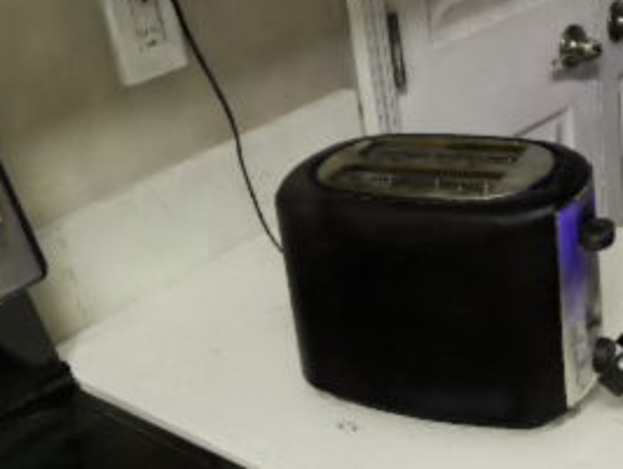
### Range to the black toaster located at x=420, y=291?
Approx. 0.740 m.

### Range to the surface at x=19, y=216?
Approx. 0.867 m.

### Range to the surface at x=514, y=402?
Approx. 0.747 m.

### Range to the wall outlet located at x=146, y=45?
Approx. 1.050 m.

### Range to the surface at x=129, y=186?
Approx. 1.076 m.

